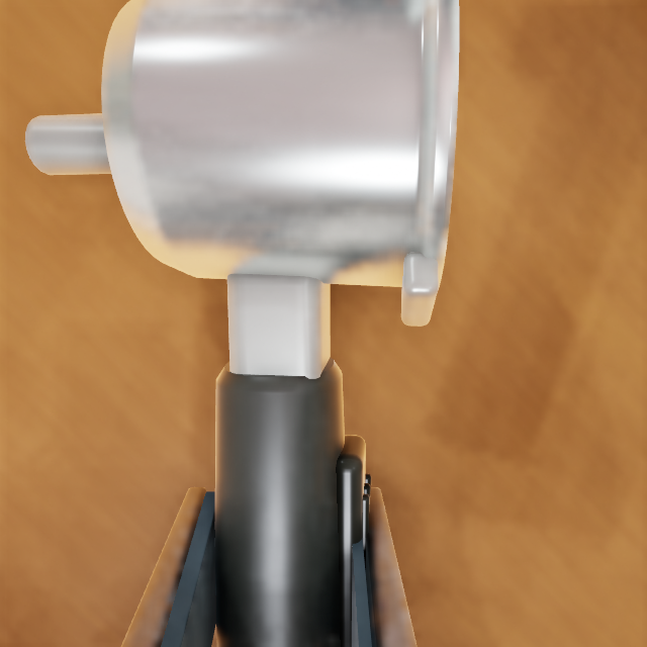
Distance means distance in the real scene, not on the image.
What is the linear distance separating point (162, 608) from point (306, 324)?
0.170 ft

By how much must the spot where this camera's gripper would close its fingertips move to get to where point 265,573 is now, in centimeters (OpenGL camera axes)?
(-0.2, 0.0, 2.1)

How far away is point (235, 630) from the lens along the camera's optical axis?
9.7 centimetres

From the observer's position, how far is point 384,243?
0.077m

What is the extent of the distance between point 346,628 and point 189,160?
8.9 cm

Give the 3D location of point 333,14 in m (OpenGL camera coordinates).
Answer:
(0.001, 0.041, -0.068)

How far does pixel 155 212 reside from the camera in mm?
79

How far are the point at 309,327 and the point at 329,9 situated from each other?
0.156ft

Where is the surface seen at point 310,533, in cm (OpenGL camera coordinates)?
(-0.2, -3.8, -9.3)

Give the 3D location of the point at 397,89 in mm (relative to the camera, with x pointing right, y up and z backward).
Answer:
(9, 30, -66)

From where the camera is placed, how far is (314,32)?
0.224 ft

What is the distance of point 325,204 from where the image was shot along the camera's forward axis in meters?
0.074

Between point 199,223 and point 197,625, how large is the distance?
6.8cm

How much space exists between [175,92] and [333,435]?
0.202 ft

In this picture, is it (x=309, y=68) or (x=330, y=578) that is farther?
(x=330, y=578)

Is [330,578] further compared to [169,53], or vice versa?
[330,578]

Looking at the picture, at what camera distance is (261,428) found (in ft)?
0.297

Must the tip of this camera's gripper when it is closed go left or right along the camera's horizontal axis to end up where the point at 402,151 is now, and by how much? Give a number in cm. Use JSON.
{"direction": "right", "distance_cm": 1.9}

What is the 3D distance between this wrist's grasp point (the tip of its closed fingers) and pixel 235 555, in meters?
0.021

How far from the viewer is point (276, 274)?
89mm

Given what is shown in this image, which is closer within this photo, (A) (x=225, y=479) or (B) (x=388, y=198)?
(B) (x=388, y=198)

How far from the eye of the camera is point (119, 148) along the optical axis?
2.98 inches

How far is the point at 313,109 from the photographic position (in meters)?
0.069
